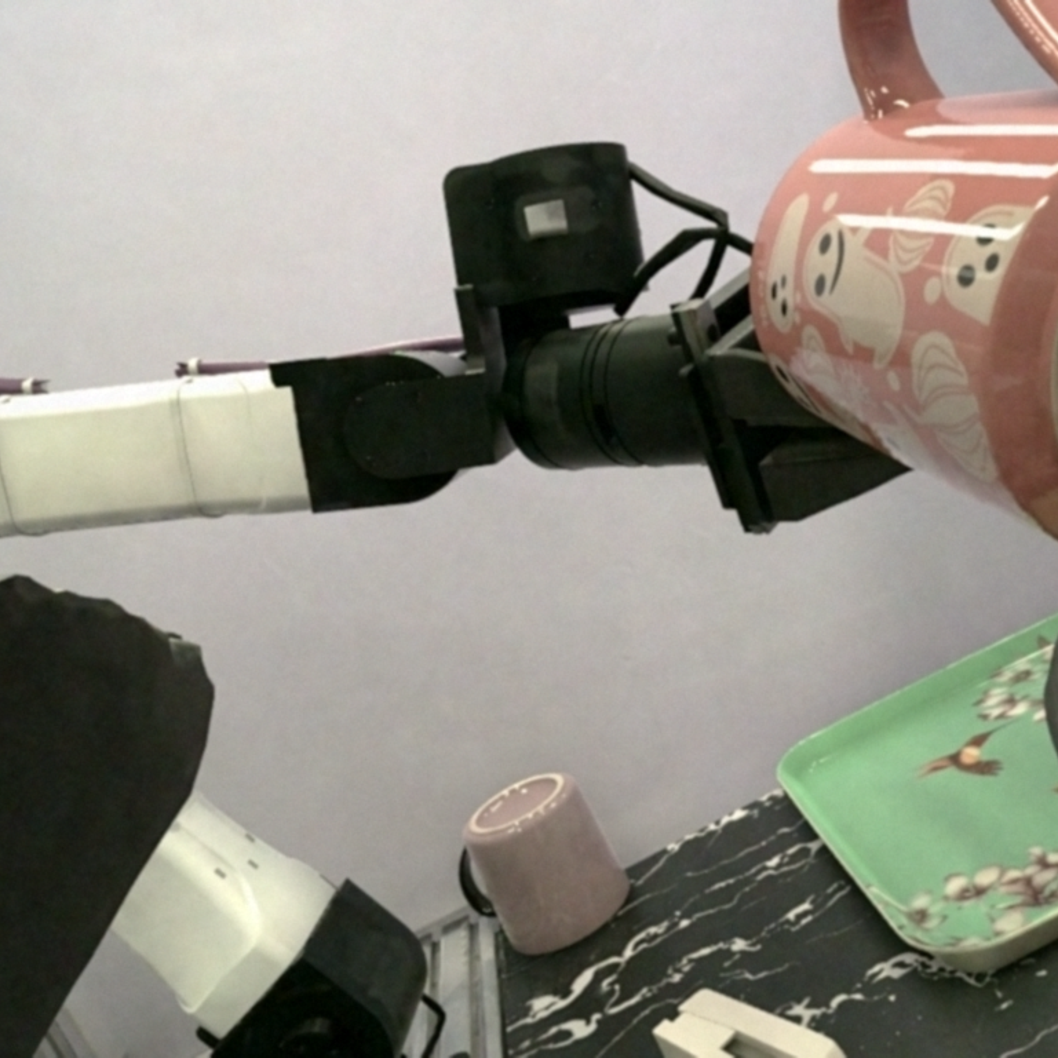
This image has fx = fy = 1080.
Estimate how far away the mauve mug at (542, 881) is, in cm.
73.1
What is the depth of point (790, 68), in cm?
80.3
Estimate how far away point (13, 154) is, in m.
0.721
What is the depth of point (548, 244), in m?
0.394
